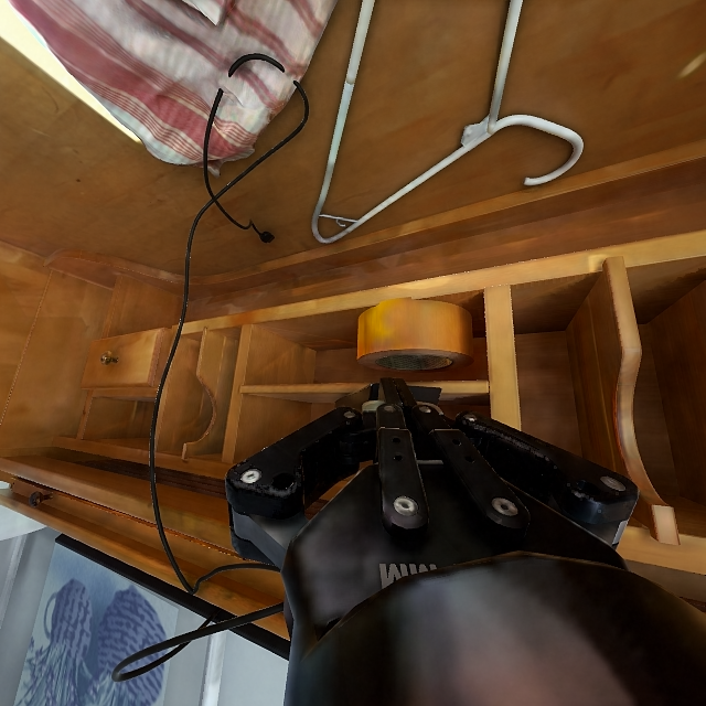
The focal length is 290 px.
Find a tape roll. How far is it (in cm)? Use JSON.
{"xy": [394, 324], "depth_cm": 25.6}
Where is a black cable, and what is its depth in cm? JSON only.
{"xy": [267, 238], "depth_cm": 42.0}
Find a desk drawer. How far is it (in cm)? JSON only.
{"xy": [142, 368], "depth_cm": 39.9}
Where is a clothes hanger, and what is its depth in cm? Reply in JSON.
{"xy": [473, 131], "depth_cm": 26.2}
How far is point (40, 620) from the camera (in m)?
0.79
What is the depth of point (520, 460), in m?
0.11
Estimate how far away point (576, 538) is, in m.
0.07
